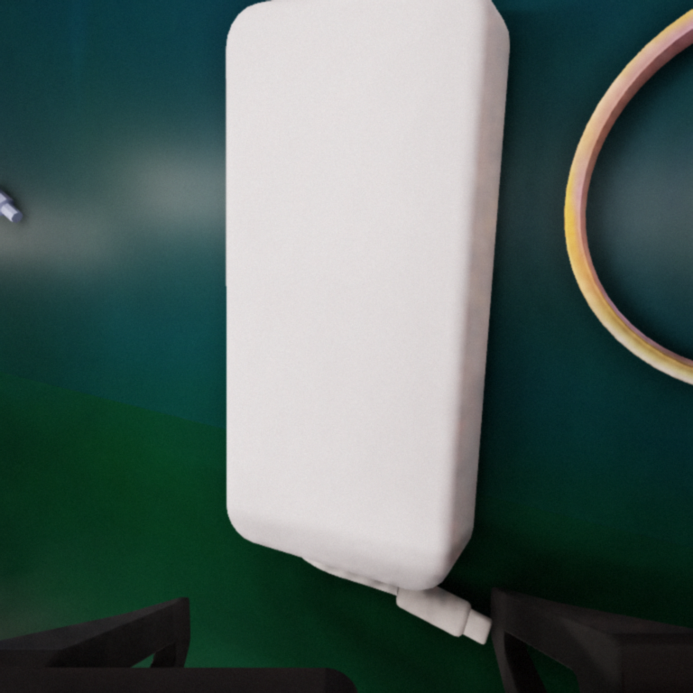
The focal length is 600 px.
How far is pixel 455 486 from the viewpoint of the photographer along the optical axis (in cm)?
14.8

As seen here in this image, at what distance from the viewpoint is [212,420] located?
214 millimetres

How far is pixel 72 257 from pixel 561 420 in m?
0.190

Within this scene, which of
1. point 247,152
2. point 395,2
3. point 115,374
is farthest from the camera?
point 115,374

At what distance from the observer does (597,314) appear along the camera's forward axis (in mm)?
141

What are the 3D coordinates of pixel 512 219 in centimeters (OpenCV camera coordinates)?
(4.4, -3.4, 15.8)

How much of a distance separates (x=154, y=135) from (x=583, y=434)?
170 millimetres

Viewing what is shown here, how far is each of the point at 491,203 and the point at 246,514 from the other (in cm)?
11.0

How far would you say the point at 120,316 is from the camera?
228mm

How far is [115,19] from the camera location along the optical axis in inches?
8.23

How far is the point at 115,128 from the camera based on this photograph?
8.51 inches

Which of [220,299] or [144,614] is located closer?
[144,614]

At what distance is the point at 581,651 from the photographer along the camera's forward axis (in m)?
0.114

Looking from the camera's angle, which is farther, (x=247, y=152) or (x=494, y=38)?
(x=247, y=152)

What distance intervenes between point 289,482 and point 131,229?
0.379ft

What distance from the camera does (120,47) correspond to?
0.688ft

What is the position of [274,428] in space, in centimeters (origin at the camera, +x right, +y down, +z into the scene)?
(-2.0, 2.3, 16.6)
